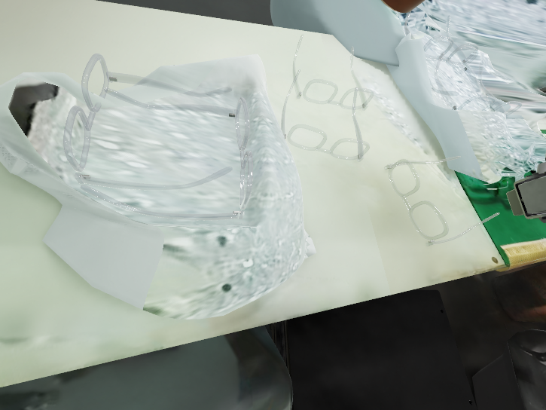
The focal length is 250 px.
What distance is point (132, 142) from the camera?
257 mm

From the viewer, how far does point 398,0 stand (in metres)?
0.200

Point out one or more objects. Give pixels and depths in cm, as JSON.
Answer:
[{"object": "yellow mesh strip", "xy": [541, 244], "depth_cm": 48.9}]

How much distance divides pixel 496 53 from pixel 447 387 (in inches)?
34.25

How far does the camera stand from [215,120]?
0.304 metres

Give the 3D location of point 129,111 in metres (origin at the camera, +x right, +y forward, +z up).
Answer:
(-0.167, 0.270, 0.107)

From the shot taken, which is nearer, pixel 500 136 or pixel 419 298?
pixel 500 136

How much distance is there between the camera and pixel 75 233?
0.759 ft

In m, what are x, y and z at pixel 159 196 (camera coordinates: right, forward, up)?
(-0.118, 0.244, 0.009)

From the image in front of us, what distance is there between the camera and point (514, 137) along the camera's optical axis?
0.516 metres

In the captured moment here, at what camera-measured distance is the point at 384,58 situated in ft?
1.851

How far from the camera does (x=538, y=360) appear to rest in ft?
3.080

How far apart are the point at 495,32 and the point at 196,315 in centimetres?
95.8

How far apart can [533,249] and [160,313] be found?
1.953 feet

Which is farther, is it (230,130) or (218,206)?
(230,130)

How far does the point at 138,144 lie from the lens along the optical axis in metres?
0.258

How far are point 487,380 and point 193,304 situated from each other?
1357mm

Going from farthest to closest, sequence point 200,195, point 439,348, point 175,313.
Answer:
point 439,348 → point 200,195 → point 175,313
